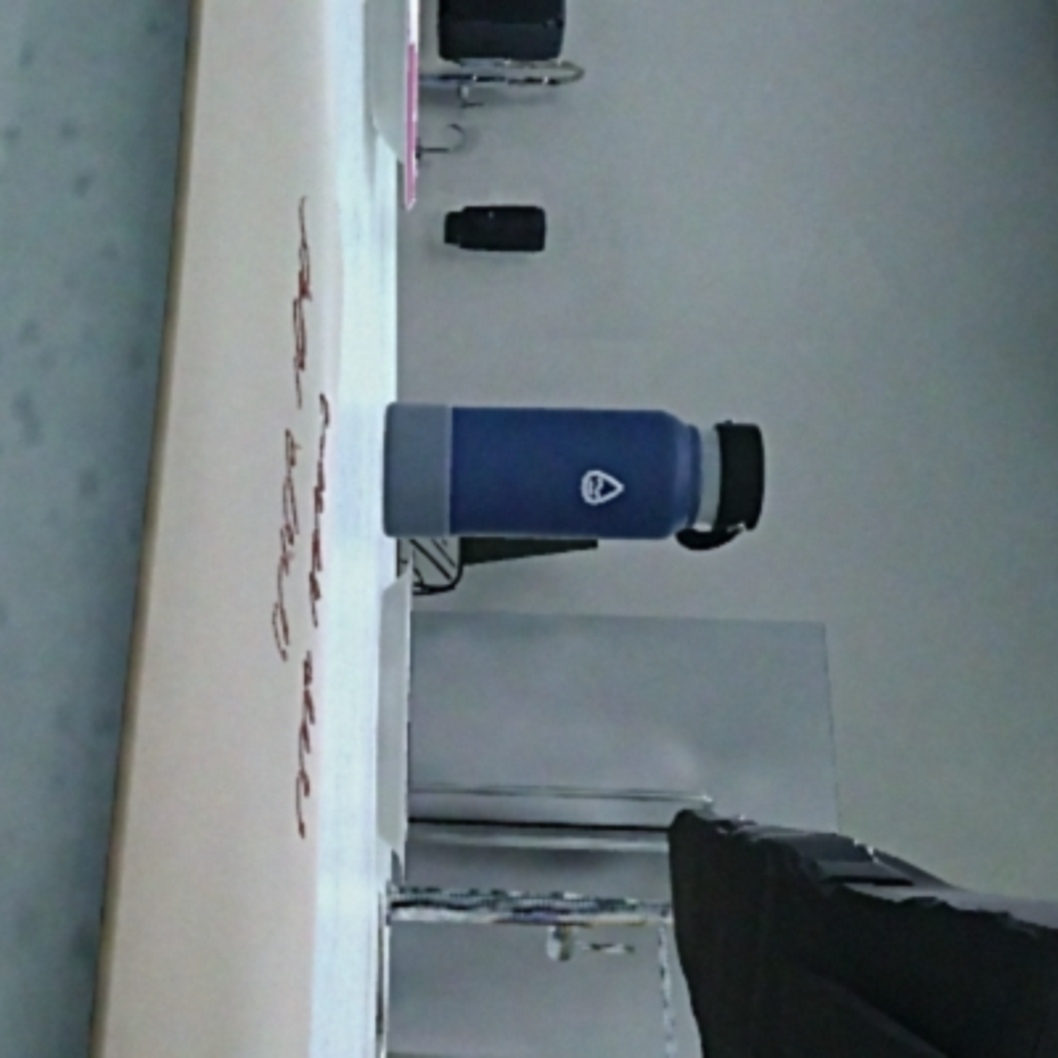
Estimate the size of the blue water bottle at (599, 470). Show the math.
Physical size ≈ 21.5 cm
Endpoints: (384, 470), (718, 470)
Apparent size = 718 - 384 = 334 px
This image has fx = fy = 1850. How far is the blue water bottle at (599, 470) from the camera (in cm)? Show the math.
Depth = focal length × physical size / apparent size = 1850 × 21.5 / 334 = 119.1 cm
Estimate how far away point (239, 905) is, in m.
0.198
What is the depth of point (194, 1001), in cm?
17.1
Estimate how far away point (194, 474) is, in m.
0.168
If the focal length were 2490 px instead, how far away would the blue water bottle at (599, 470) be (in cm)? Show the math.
Depth = focal length × physical size / apparent size = 2490 × 21.5 / 334 = 160.3 cm
